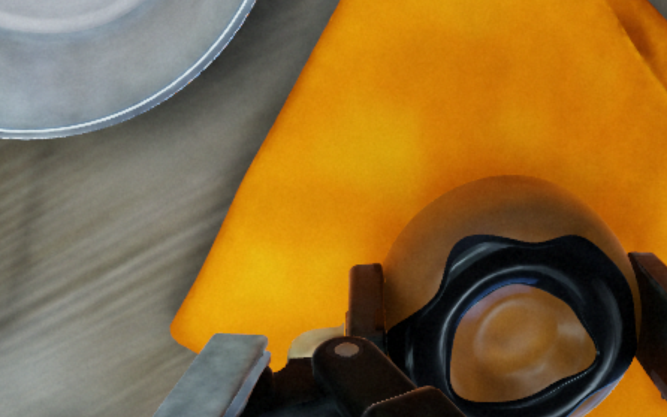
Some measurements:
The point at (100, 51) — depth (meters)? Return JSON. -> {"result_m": 0.184}
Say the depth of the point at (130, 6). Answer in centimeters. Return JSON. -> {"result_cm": 18.6}
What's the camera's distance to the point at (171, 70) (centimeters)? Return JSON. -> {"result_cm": 17.0}
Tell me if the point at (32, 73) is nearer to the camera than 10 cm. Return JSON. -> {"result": false}
